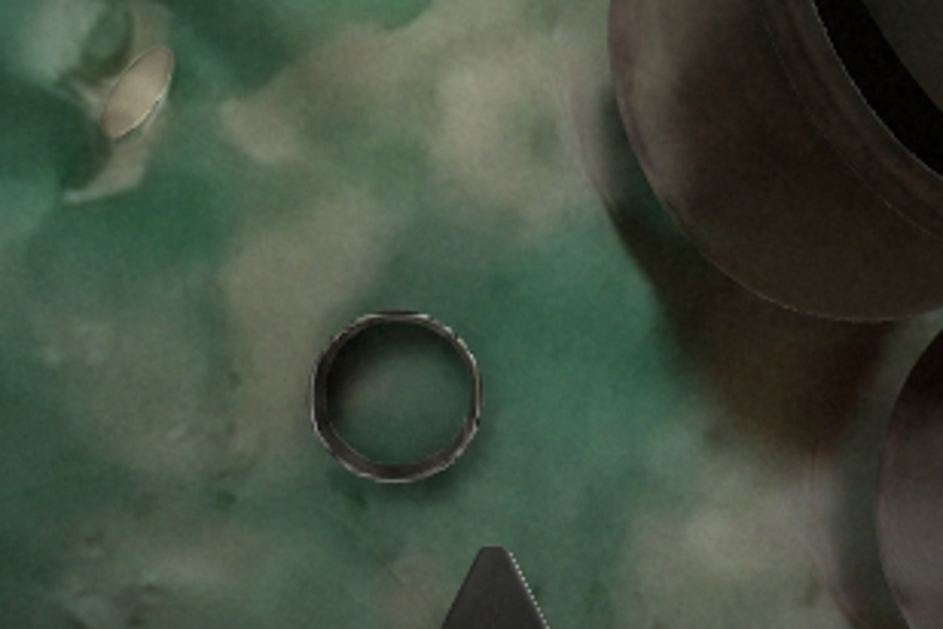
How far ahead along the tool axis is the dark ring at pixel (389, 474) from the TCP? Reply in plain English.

The dark ring at pixel (389, 474) lies ahead of the gripper tips, along the gripper axis, by 8.6cm.

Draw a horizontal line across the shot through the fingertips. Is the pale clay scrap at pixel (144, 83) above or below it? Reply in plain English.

In the shot, the pale clay scrap at pixel (144, 83) is above the fingertips.

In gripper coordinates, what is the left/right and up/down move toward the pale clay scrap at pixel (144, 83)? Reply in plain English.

In the end effector's frame, pointing the fingers straight at the pale clay scrap at pixel (144, 83) calls for a shift of 12.2cm to the left and 8.0cm up.

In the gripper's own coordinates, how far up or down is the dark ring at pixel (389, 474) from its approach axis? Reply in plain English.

In the gripper frame, the vertical correction needed to align with the dark ring at pixel (389, 474) is 4.0cm down.

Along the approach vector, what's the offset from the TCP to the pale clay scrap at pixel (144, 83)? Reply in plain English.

The forward offset of the pale clay scrap at pixel (144, 83) from the gripper's fingertips along the tool axis is 15.2cm.

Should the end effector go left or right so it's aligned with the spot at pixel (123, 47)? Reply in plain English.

Relative to my fingers, the spot at pixel (123, 47) is on my left.

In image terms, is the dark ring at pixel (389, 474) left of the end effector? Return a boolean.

True

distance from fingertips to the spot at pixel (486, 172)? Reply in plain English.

The distance from the fingertips to the spot at pixel (486, 172) is 16.3cm.

